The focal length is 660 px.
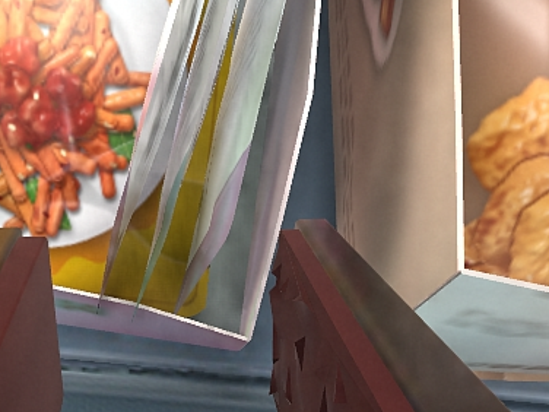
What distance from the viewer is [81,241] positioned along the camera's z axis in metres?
0.192

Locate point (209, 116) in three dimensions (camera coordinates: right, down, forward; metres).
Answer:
(-0.020, -0.026, 0.197)

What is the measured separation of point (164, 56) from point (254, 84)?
0.069 feet

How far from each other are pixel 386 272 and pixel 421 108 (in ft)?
0.134

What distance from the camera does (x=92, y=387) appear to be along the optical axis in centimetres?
20.0

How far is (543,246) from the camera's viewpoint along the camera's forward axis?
0.601ft

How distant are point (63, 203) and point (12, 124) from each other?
2.7 cm

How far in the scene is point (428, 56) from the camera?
0.142m

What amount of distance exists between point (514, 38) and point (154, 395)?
14.0 centimetres

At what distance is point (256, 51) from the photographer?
0.155 metres

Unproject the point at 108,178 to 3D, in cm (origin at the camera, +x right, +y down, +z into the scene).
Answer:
(-4.9, -0.8, 19.1)

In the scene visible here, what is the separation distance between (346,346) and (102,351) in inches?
6.39

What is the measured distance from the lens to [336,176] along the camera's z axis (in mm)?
230

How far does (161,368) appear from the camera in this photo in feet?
0.649

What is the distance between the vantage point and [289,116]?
0.173 m

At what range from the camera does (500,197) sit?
177mm

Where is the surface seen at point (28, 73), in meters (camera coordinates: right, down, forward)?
(-0.070, -0.038, 0.184)
